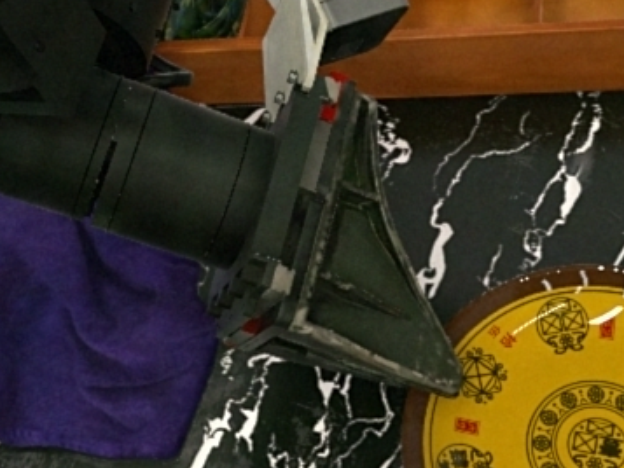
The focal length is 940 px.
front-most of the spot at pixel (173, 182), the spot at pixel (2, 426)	the spot at pixel (173, 182)
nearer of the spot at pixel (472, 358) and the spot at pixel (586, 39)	the spot at pixel (472, 358)
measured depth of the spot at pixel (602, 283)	38.6 cm
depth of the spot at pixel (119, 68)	37.3 cm
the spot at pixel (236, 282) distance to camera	34.6 cm
